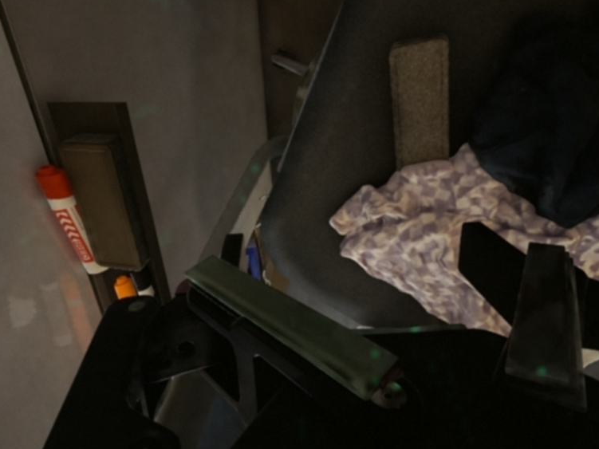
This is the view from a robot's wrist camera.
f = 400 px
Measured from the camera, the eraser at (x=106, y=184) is 328 millimeters away.
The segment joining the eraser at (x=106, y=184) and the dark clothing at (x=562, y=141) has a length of 406 millimeters.
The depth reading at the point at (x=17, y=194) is 309 millimeters.
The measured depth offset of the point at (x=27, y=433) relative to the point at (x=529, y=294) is 247 millimeters.
